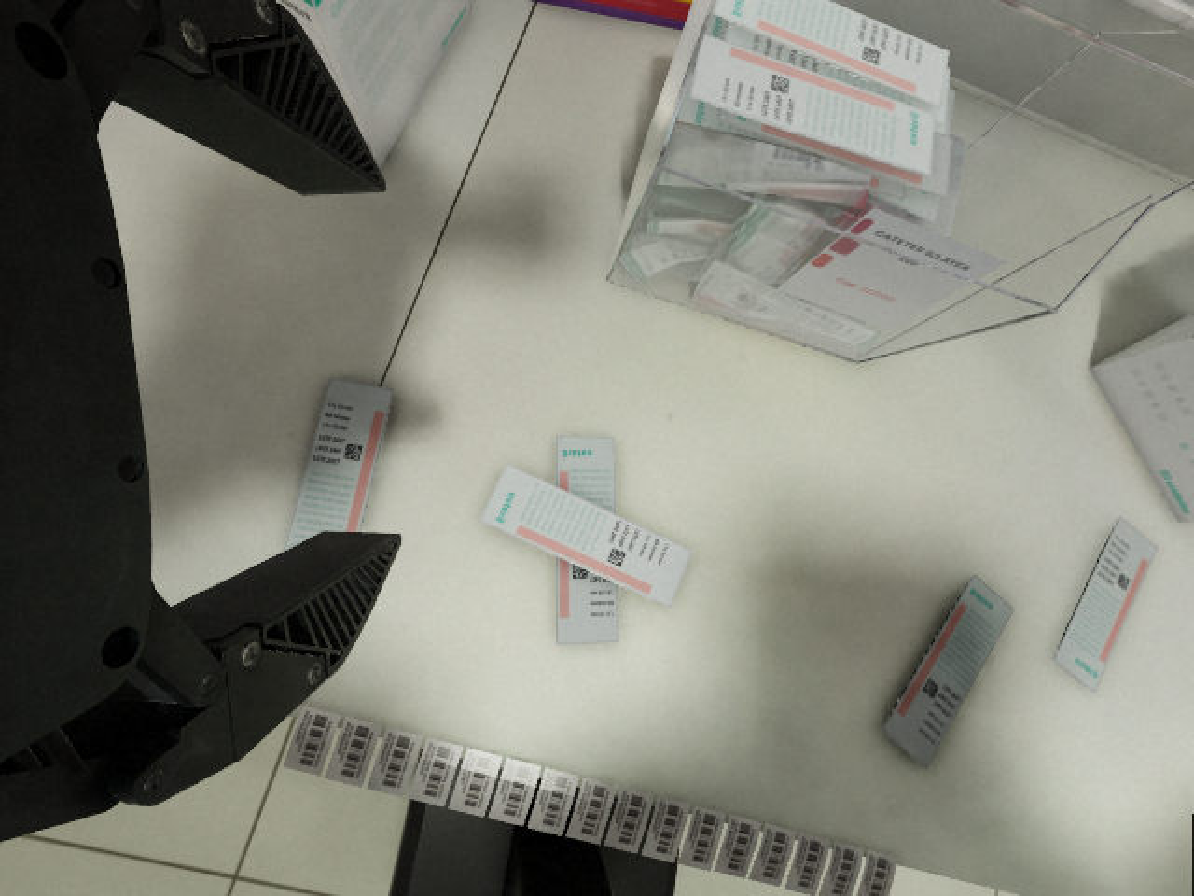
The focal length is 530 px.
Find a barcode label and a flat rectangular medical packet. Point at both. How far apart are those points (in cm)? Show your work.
Barcode label: pixel (670, 824), depth ≈ 30.7 cm
Flat rectangular medical packet: pixel (605, 551), depth ≈ 31.5 cm
Difference in the image plane ≈ 16.0 cm
Depth difference = 31.5 - 30.7 = 0.8 cm
Distance = sqrt(difference in the image plane^2 + depth difference^2) = sqrt(16.0^2 + 0.8^2) = 16.0 cm
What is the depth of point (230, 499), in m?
0.301
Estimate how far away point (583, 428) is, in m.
0.344
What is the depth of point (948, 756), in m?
0.344
